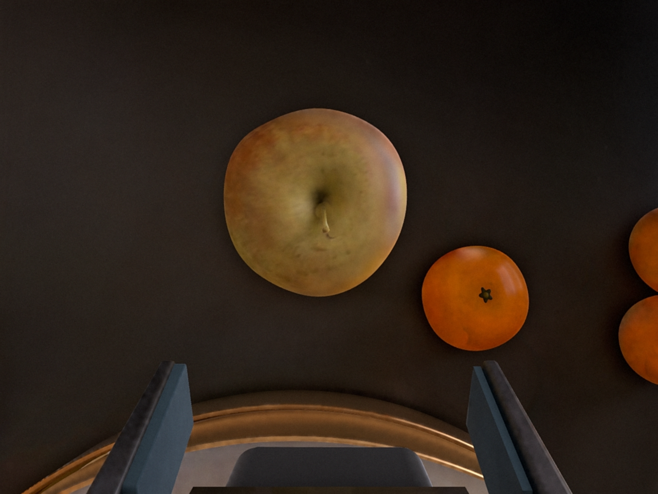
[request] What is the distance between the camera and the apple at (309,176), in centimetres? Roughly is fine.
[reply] It's roughly 21 cm from the lens.
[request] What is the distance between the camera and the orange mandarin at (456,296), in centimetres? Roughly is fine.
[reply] It's roughly 23 cm from the lens.
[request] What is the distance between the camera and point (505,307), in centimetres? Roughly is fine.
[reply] It's roughly 23 cm from the lens.
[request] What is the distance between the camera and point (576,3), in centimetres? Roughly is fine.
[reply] It's roughly 28 cm from the lens.
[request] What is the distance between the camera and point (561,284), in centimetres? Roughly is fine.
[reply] It's roughly 27 cm from the lens.
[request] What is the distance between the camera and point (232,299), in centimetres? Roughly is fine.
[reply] It's roughly 26 cm from the lens.
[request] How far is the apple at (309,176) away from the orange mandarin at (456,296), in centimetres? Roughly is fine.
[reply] It comes to 8 cm.
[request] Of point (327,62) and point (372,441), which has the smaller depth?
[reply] The closer one is point (372,441).
